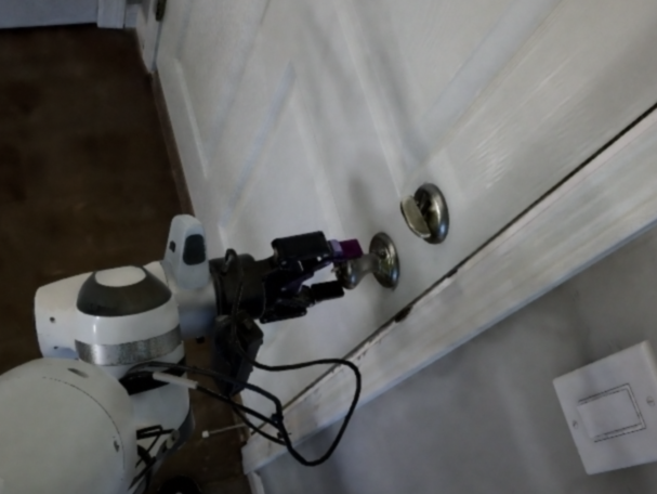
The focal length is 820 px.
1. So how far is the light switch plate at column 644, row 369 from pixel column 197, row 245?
approx 457 mm
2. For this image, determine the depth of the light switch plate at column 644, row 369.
Around 575 mm.
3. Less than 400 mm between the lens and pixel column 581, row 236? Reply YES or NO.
NO
